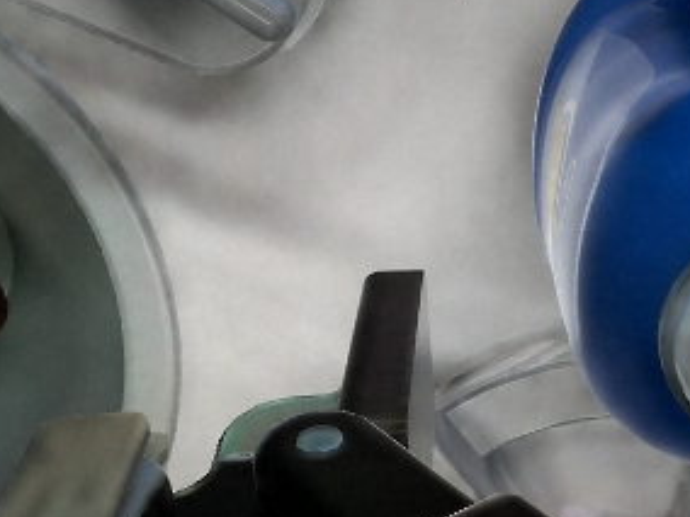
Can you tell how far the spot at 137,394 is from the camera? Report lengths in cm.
27 cm
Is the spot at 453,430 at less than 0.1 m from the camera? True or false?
false
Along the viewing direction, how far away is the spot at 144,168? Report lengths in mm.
261 mm
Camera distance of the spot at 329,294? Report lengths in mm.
265 mm
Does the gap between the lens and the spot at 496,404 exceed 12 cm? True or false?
true
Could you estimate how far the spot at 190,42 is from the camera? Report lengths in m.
0.23 m
